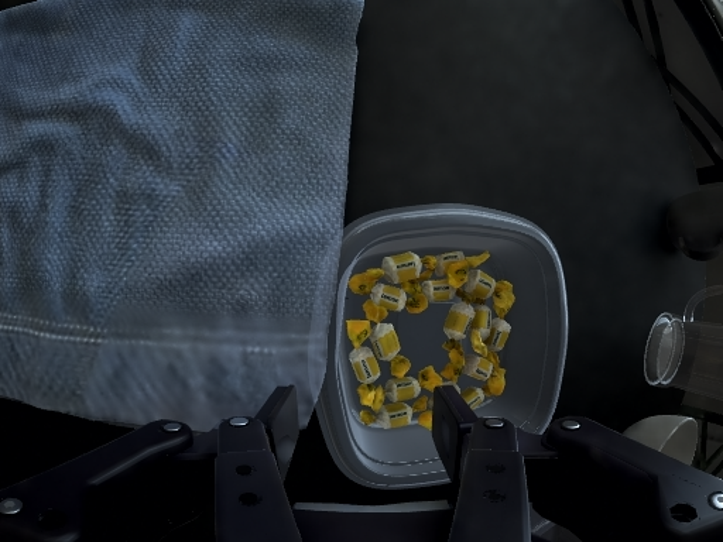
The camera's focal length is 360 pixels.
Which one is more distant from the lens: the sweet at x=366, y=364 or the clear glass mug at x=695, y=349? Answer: the clear glass mug
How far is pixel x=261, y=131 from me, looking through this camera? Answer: approximately 21.4 centimetres
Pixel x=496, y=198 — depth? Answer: approximately 26.8 centimetres
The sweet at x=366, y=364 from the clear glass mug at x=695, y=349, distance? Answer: approximately 37.1 centimetres
